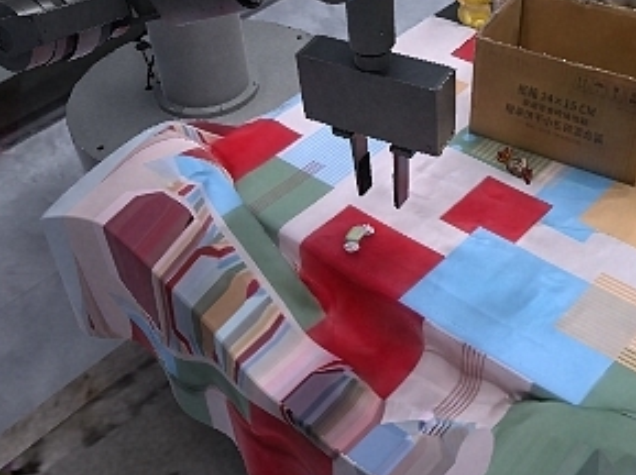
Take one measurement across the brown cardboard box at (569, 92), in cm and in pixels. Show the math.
Real size ≈ 21.5 cm
Endpoints: (549, 160), (597, 2)
Size in pixels = √((597 − 549)² + (160 − 2)²) = 165 px
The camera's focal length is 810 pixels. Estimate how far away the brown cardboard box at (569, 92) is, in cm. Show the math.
Distance = focal length × real size / size in pixels = 810 × 21.5 / 165 = 105.5 cm
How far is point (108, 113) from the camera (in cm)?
144.3
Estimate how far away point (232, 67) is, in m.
1.393
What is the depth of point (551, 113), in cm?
102.7
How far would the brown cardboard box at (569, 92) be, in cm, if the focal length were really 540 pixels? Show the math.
Distance = focal length × real size / size in pixels = 540 × 21.5 / 165 = 70.4 cm
